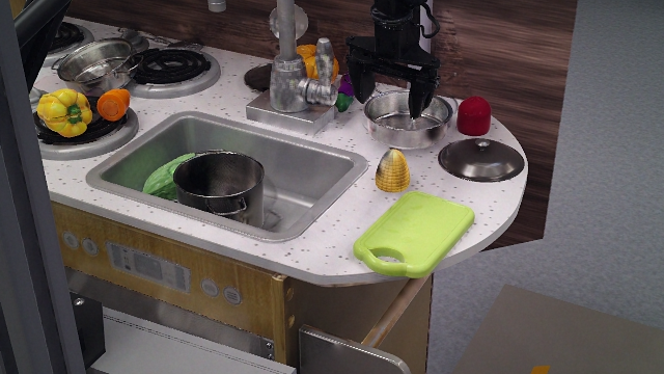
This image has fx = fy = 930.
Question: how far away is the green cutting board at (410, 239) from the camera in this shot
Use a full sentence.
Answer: The camera depth at the green cutting board at (410, 239) is 0.864 m.

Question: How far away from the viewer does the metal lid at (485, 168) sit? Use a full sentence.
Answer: The distance from the camera to the metal lid at (485, 168) is 0.978 m.

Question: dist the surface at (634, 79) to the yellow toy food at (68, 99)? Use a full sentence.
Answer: Measured point to point, the surface at (634, 79) and the yellow toy food at (68, 99) are 1.874 m apart.

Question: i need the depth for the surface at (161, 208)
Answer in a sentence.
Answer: The camera's distance to the surface at (161, 208) comes out to 0.925 m.

